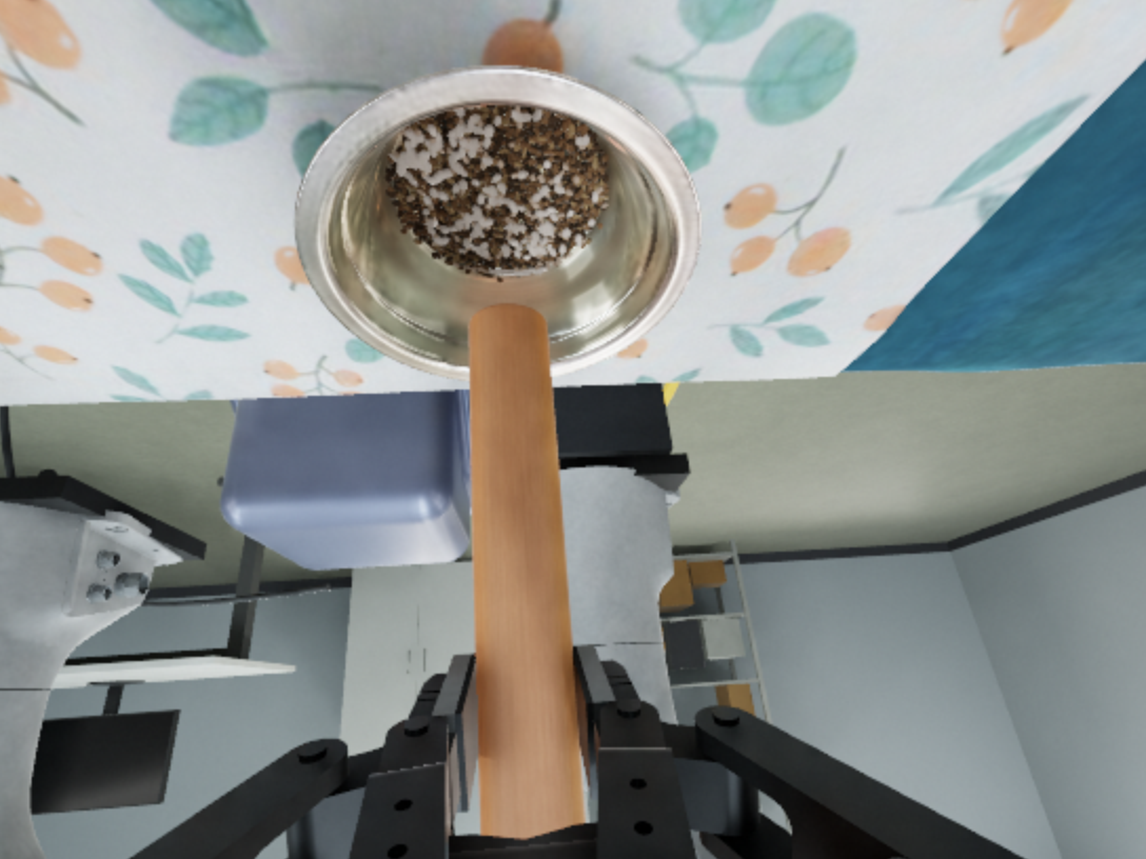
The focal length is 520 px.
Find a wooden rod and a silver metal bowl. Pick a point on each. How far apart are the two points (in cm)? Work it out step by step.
Wooden rod: pixel (512, 775), depth ≈ 12.7 cm
Silver metal bowl: pixel (354, 215), depth ≈ 17.6 cm
Offset across the image ≈ 17.0 cm
Depth offset = 17.6 − 12.7 = 4.9 cm
Total distance = √(offset across the image² + depth offset²) = √(17.0² + 4.9²) = 17.7 cm
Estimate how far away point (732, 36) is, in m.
0.160
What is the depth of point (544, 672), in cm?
13.4
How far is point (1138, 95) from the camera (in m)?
0.189
